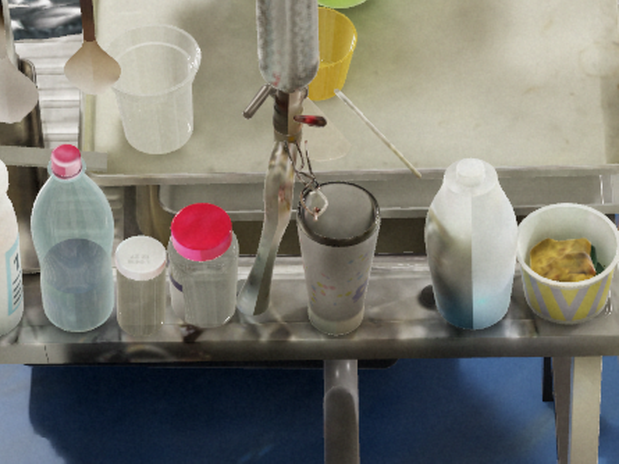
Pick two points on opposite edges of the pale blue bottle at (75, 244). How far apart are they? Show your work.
Actual size ≈ 8.1 cm
Edges: (33, 244), (112, 244)
Size in the image = 112 - 33 = 79 px
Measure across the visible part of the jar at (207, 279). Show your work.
Actual size ≈ 7.0 cm
Edges: (170, 279), (237, 279)
Size in the image = 237 - 170 = 67 px
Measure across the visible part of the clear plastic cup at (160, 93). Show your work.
Actual size ≈ 13.9 cm
Edges: (146, 23), (172, 149)
Size in the image = √((172 - 146)² + (149 - 23)²) = 129 px
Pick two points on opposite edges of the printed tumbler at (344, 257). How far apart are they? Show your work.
Actual size ≈ 7.3 cm
Edges: (301, 257), (372, 257)
Size in the image = 372 - 301 = 71 px
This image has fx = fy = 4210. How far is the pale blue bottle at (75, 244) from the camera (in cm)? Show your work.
Depth = focal length · actual size / size in the image = 4210 · 8.1 / 79 = 431.7 cm
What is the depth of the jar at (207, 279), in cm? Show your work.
Depth = focal length · actual size / size in the image = 4210 · 7.0 / 67 = 439.9 cm
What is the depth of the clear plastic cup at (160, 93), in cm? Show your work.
Depth = focal length · actual size / size in the image = 4210 · 13.9 / 129 = 453.6 cm
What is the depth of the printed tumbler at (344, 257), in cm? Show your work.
Depth = focal length · actual size / size in the image = 4210 · 7.3 / 71 = 432.9 cm
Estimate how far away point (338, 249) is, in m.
4.28
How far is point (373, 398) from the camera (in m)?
5.30
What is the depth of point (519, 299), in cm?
441.8
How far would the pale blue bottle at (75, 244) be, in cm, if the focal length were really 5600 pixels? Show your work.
Depth = focal length · actual size / size in the image = 5600 · 8.1 / 79 = 574.2 cm
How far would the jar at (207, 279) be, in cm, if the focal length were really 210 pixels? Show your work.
Depth = focal length · actual size / size in the image = 210 · 7.0 / 67 = 21.9 cm
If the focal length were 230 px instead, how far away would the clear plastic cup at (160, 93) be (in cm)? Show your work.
Depth = focal length · actual size / size in the image = 230 · 13.9 / 129 = 24.8 cm
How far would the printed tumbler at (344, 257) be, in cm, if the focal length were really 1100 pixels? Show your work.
Depth = focal length · actual size / size in the image = 1100 · 7.3 / 71 = 113.1 cm
